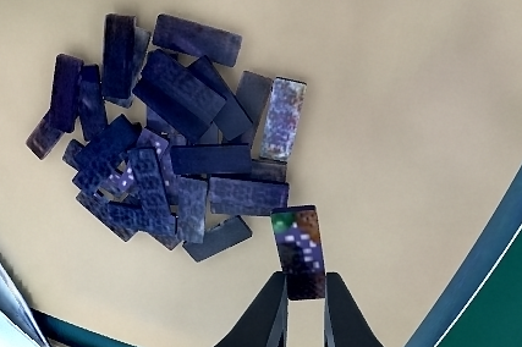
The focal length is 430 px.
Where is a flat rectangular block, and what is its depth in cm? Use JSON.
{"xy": [302, 238], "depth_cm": 9.7}
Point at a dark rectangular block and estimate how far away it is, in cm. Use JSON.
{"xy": [191, 38], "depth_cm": 12.2}
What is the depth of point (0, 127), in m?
0.14
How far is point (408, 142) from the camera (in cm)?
14.1
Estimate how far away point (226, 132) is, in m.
0.14
